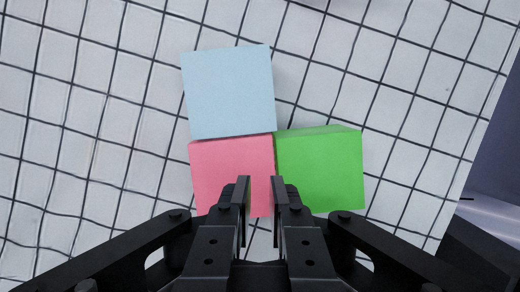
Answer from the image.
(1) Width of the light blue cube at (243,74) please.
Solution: I'd say 72 millimetres.
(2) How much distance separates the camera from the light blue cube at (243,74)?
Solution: About 226 millimetres.
